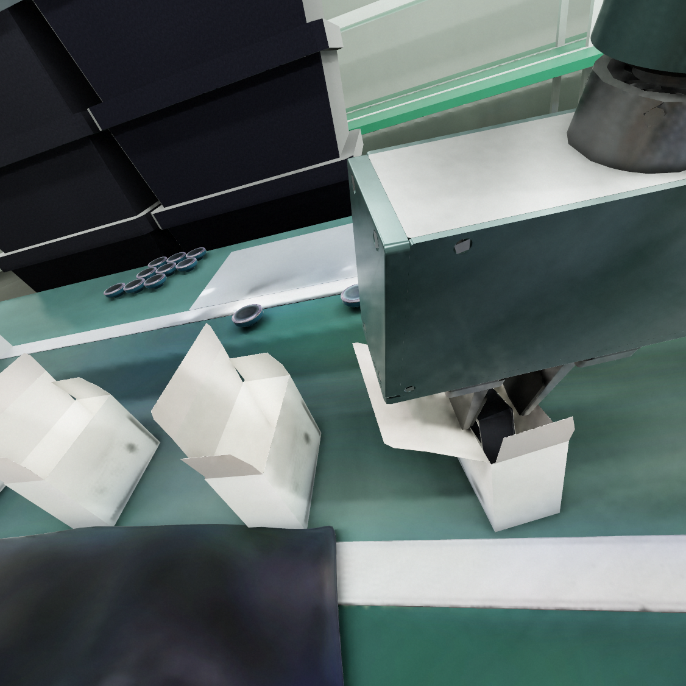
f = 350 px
Taking depth into account, what's the distance between the spot at (619, 292) and the white carton at (240, 423) in cm? Digits only.

28.8

Depth reading at the white carton at (240, 423) in cm? Digits only.

31.7

Tell me the distance from the viewpoint to the spot at (196, 575). Measure in cm. Digits only.

27.7

Less than 40 cm from the camera: is that where the spot at (563, 649) is? (Y/N)

Y

How far away does the spot at (446, 329) sit from the point where this was shot in cm? Digits only.

11.0

How much distance separates the camera from the spot at (654, 671) in cm? Digits only.

18.7

Find the distance between the spot at (250, 387) and the camera. Measure in cm. Digits only.

33.9

What is the distance between the camera and the spot at (619, 292) in cm? Digits only.

11.3

